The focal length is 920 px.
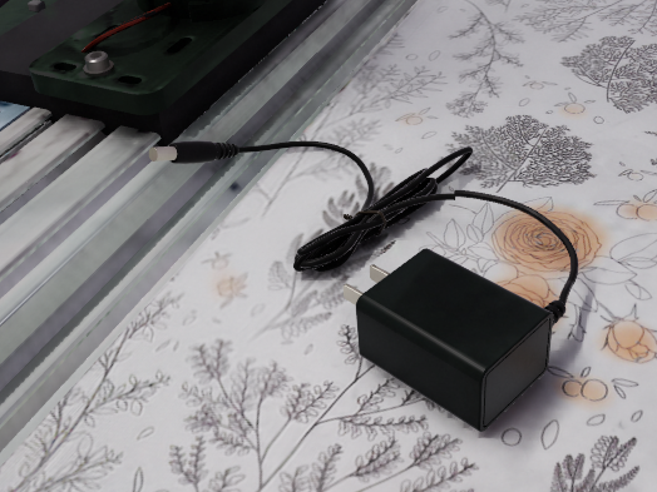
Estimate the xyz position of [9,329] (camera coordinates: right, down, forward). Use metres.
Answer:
(-0.110, 0.029, 0.323)

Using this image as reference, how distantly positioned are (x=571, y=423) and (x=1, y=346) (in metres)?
0.191

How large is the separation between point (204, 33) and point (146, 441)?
0.220m

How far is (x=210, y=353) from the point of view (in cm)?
30.5

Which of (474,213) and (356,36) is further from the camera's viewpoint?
(356,36)

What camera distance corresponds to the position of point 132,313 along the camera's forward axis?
0.351m

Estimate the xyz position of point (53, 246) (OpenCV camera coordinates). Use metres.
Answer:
(-0.108, 0.000, 0.366)

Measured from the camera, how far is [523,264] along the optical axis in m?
0.328

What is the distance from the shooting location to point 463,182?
0.371 meters

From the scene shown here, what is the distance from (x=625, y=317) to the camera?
0.994ft

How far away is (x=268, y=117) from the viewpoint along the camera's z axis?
1.534 feet

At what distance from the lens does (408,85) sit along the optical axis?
17.21 inches

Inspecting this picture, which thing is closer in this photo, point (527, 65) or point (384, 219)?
point (384, 219)

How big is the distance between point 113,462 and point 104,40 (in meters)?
0.229

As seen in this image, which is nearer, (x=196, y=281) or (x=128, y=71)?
(x=196, y=281)

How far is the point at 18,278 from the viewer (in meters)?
0.351

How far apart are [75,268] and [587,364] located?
188 mm

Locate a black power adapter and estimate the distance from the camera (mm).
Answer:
(463, 343), 262 mm
